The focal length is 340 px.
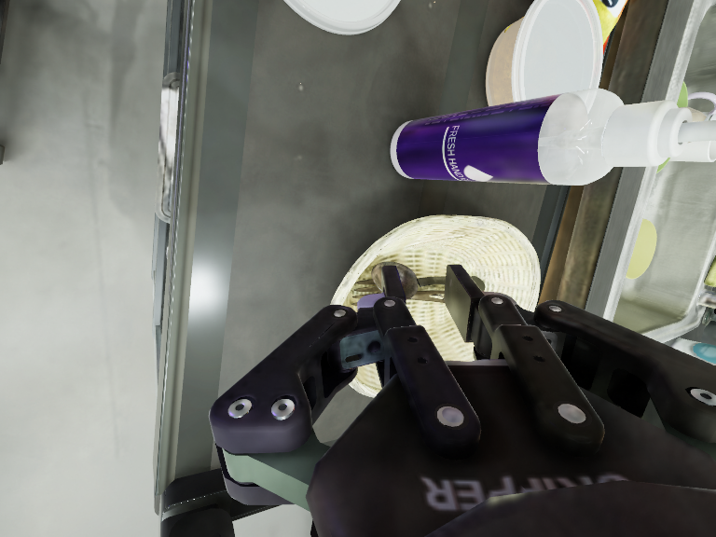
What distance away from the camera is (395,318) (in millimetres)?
114

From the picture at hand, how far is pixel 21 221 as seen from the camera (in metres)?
0.775

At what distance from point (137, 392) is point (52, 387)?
0.194 m

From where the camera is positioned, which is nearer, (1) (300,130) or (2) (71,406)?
(1) (300,130)

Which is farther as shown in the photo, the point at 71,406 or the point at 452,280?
the point at 71,406

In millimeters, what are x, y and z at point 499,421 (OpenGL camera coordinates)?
(32, -35, -76)

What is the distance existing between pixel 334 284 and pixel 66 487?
121.8 cm

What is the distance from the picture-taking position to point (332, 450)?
0.071 m

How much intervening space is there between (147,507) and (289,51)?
1.423 meters

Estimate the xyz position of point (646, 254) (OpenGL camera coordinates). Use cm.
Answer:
(61.1, 3.1, -71.4)

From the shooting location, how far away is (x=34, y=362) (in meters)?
0.853

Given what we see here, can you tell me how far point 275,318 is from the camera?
26.5 cm

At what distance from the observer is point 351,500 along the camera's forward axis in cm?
6.1

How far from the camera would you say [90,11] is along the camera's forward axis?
0.748 m

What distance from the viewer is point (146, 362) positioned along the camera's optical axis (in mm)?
987

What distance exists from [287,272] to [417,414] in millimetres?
200

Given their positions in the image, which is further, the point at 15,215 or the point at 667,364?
the point at 15,215

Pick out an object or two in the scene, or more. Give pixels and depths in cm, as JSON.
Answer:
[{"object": "purple pump bottle", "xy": [570, 133], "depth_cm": 15.9}]
